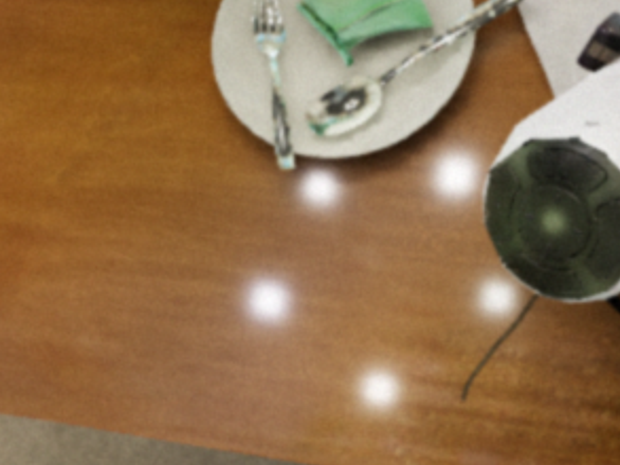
### If you stretched a string from point (367, 218) straight to the silver spoon at (329, 119), how long would it be?
about 91 mm

### If you stretched a string from point (170, 455) straight to point (274, 53), how long would it be?
about 954 mm

### If you stretched a string from the silver fork at (280, 110) straight to point (282, 51), how long would it be?
about 74 mm

### If you stretched a string from point (468, 151) straight to point (362, 385), how long would it be?
about 210 mm

### How far back from the lens is the silver fork at (280, 110)?
about 664 mm

### the depth at the silver spoon at (329, 119)?
about 679 mm

